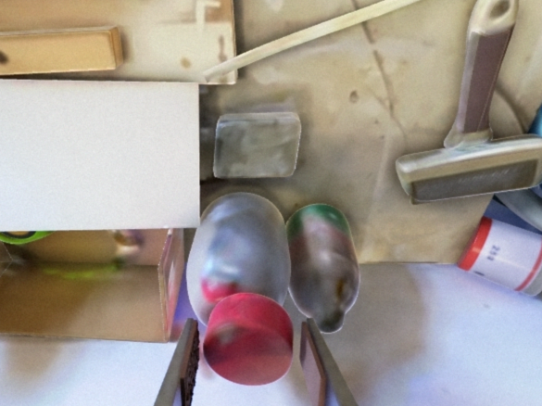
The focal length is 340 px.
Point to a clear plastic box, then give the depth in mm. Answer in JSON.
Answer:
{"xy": [241, 157], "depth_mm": 248}

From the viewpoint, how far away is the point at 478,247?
1.033ft

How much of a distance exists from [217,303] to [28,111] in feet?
0.540

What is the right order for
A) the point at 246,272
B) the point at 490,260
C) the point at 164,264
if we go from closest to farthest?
1. the point at 246,272
2. the point at 164,264
3. the point at 490,260

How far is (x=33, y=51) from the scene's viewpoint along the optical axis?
0.189 meters

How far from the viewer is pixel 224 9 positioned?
205mm

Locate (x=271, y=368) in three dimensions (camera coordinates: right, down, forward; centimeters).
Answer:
(-0.1, 8.9, 17.4)

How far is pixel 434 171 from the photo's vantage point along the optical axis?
0.265 metres

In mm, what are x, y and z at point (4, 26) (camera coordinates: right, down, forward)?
(-157, -102, 196)

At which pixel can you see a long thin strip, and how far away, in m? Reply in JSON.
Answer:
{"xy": [394, 2], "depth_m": 0.222}

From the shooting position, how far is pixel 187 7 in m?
0.202

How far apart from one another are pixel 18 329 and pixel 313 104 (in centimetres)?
28.2

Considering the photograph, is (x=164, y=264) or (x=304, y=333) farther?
(x=164, y=264)

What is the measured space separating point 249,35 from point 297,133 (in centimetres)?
6.8

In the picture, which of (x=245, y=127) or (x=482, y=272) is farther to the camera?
(x=482, y=272)

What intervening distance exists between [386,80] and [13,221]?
0.271m

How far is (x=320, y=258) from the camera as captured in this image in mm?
239

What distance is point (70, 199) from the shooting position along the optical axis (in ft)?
0.719

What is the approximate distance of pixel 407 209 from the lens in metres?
0.308
